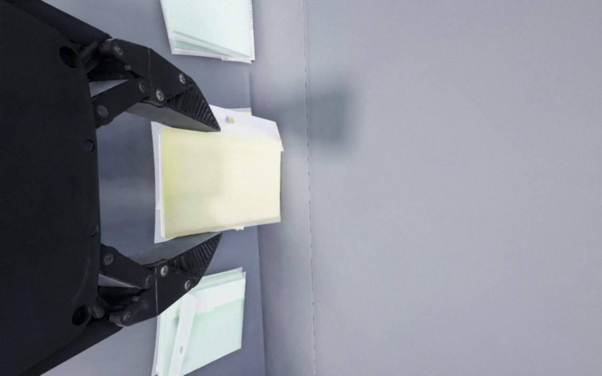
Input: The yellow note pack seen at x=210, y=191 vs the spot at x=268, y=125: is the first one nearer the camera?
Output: Yes.
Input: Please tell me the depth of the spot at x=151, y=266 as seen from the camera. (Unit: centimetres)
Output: It's about 11.1 cm away.
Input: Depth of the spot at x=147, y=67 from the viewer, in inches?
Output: Maybe 4.2 in.
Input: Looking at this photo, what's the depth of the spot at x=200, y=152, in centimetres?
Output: Roughly 17.6 cm.
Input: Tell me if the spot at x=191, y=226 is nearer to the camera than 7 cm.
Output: No.
